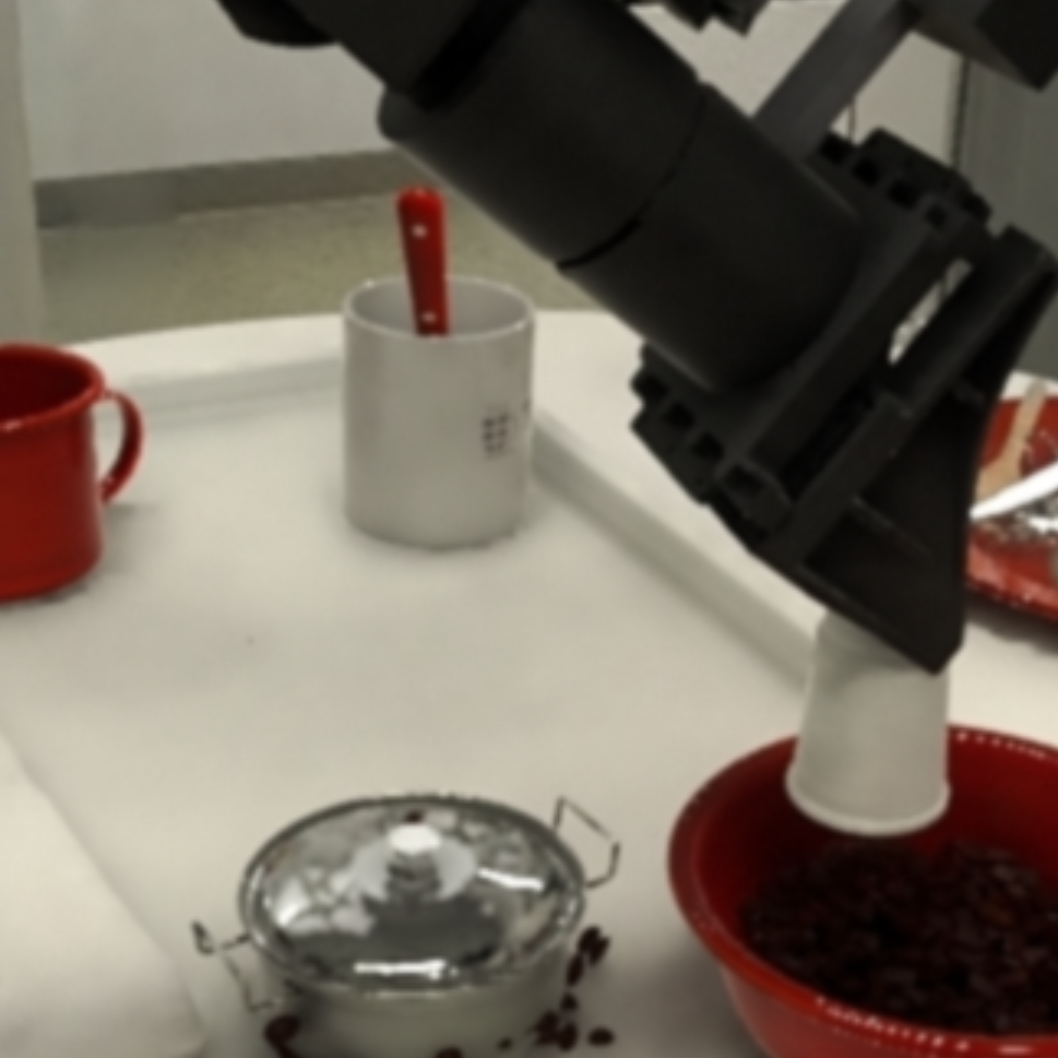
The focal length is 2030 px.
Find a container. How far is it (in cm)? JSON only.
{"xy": [872, 768], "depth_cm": 54.8}
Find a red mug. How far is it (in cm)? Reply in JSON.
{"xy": [11, 512], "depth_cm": 78.0}
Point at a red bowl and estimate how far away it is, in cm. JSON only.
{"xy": [1036, 1000], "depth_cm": 60.4}
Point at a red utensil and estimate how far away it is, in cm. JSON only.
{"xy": [417, 247], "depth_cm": 79.1}
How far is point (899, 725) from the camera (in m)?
0.544
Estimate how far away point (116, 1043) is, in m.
0.548
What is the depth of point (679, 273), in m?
0.459
